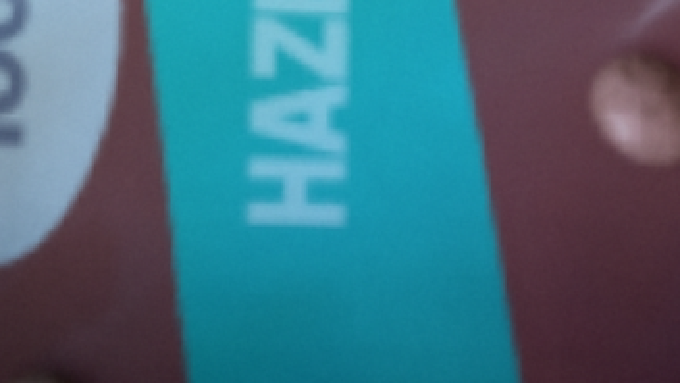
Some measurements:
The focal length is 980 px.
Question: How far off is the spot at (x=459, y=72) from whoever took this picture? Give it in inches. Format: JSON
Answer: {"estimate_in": 3.1}

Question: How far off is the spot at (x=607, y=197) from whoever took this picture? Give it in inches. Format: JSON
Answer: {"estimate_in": 3.0}

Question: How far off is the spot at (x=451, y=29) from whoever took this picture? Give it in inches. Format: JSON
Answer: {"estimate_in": 3.1}

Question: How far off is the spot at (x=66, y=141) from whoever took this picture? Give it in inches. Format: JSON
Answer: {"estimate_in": 3.1}

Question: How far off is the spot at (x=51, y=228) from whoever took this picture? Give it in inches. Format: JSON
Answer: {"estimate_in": 3.0}

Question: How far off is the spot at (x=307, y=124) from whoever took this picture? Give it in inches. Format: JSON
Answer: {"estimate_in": 3.1}

